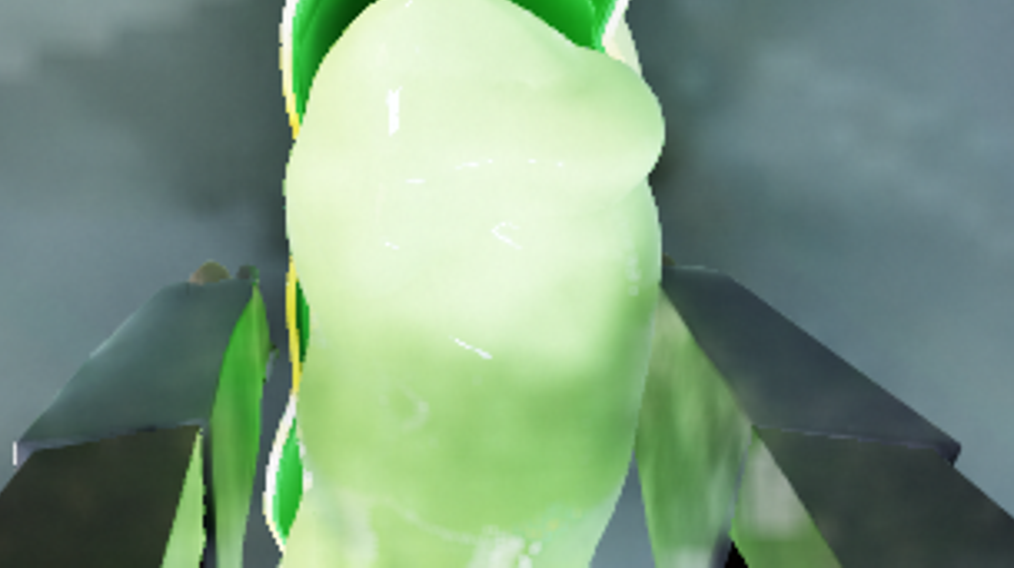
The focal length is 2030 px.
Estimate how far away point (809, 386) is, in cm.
13.8
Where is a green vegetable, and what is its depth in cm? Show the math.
Pixel: (403, 320)
Opposite edges: (286, 195), (654, 208)
Size in pixels = sqrt((654 - 286)^2 + (208 - 195)^2) = 368 px
Physical size: about 2.4 cm
Depth = focal length * physical size / size in pixels = 2030 * 2.4 / 368 = 13.2 cm
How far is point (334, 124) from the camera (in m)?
0.13
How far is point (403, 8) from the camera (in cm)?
12.4
